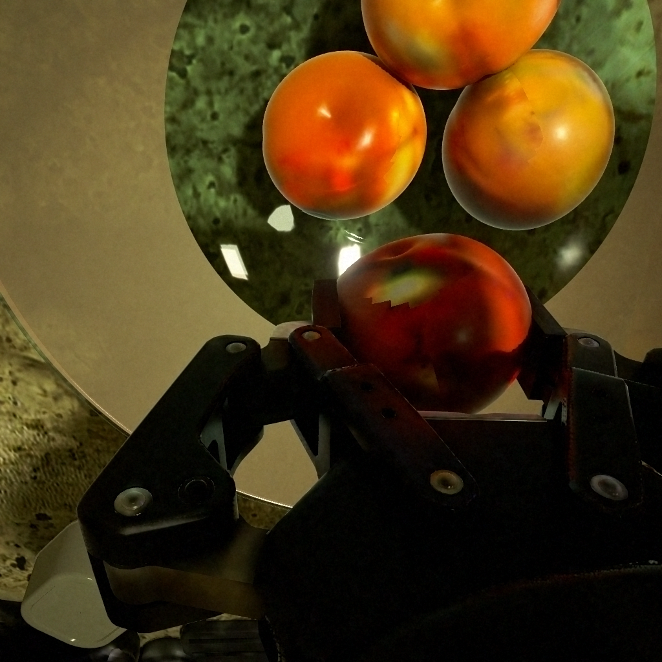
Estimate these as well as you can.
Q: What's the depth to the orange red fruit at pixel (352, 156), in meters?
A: 0.167 meters
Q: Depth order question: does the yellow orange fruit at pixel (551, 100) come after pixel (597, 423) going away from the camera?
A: yes
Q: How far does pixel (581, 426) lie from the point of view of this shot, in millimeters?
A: 89 millimeters
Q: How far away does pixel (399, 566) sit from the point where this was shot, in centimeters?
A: 7.0 centimeters
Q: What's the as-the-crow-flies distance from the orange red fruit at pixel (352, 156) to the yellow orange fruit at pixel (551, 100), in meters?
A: 0.067 meters
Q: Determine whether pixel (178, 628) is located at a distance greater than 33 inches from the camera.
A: no
